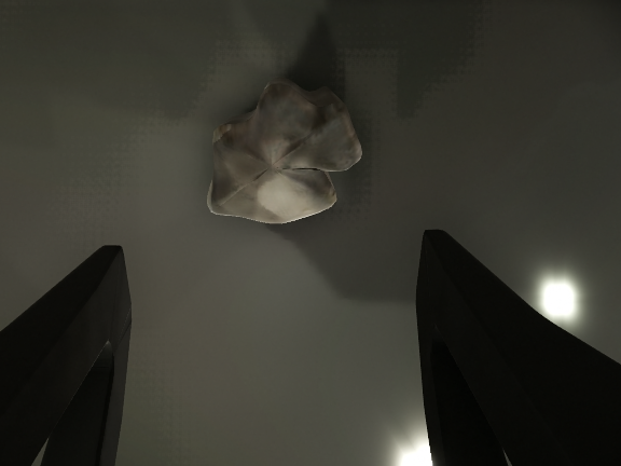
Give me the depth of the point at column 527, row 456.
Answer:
Approx. 3.1 inches
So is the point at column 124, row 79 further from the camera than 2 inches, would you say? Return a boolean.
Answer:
True
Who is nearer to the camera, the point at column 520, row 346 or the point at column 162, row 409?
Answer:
The point at column 520, row 346
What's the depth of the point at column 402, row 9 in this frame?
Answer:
Approx. 5.2 inches
